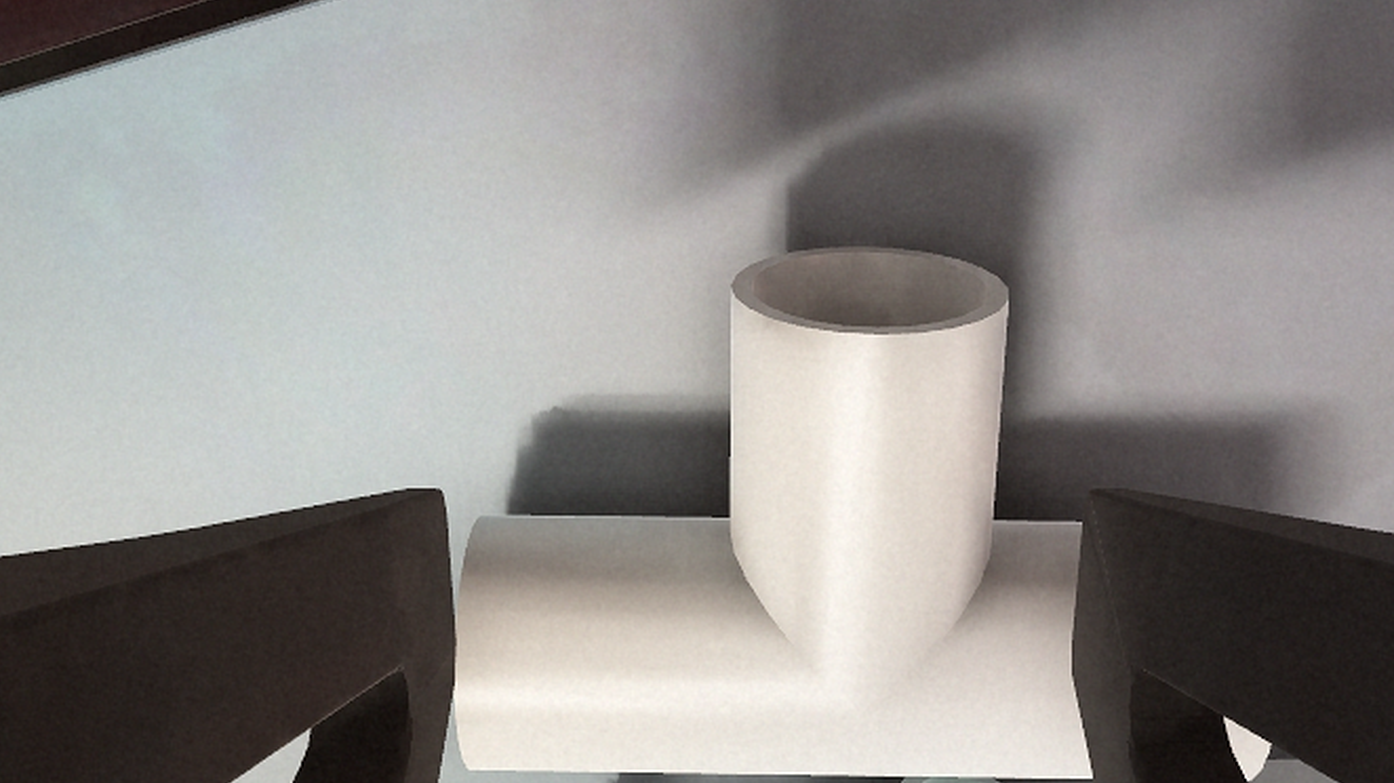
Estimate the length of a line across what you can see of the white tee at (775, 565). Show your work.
True span: about 4.7 cm
Opposite edges: (772, 774), (780, 254)
Span in the image = sqrt((780 - 772)^2 + (774 - 254)^2) = 520 px
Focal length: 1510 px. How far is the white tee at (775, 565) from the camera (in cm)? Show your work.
Depth = focal length * true span / span in the image = 1510 * 4.7 / 520 = 13.6 cm
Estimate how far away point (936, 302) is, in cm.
14.0
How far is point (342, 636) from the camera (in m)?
0.078
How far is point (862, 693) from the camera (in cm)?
13.2
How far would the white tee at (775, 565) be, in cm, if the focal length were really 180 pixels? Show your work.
Depth = focal length * true span / span in the image = 180 * 4.7 / 520 = 1.6 cm
